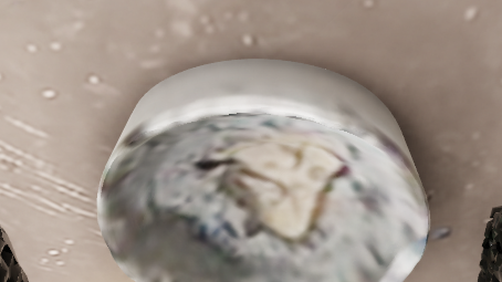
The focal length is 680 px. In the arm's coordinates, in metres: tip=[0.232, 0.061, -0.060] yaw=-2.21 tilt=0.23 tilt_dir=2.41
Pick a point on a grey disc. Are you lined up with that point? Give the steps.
Grey disc: pixel (225, 171)
Going straight down, the gripper lands at: (257, 188)
Offset right in the picture ≈ -0.005 m
Offset up in the picture ≈ 0.004 m
Picture right, in the arm's axes = (cos(yaw), sin(yaw)) = (cos(-2.21), sin(-2.21)) = (-0.597, -0.803)
Picture up, in the arm's axes = (-sin(yaw), cos(yaw)) = (0.803, -0.597)
Move = offset right · picture right + offset up · picture up = -0.005 · (-0.597, -0.803) + 0.004 · (0.803, -0.597) = (0.006, 0.002) m
New position = tip + move = (0.232, 0.061) + (0.006, 0.002) = (0.238, 0.063) m
Distance to move = √(0.006² + 0.002²) = 0.006 m
Lined up (within 0.02 m)? 0.006 < 0.02, so yes
